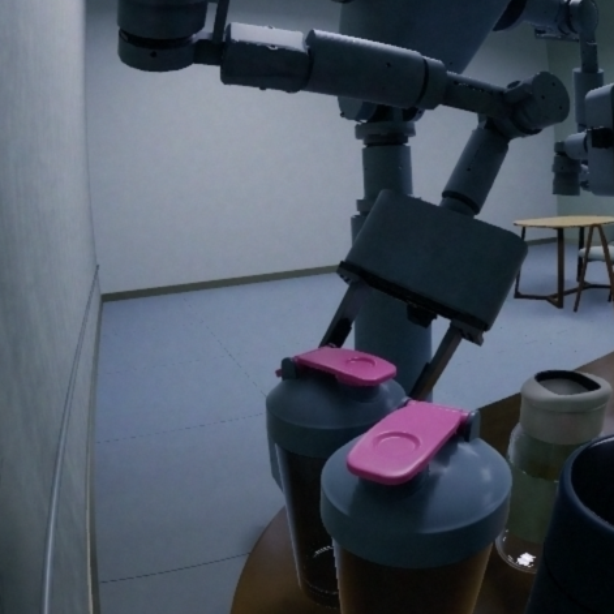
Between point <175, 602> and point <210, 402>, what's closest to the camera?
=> point <175, 602>
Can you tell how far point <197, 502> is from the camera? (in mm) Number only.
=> 1384
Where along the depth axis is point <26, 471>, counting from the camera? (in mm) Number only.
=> 710
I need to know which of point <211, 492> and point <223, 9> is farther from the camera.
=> point <211, 492>
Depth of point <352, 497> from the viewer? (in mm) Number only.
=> 197
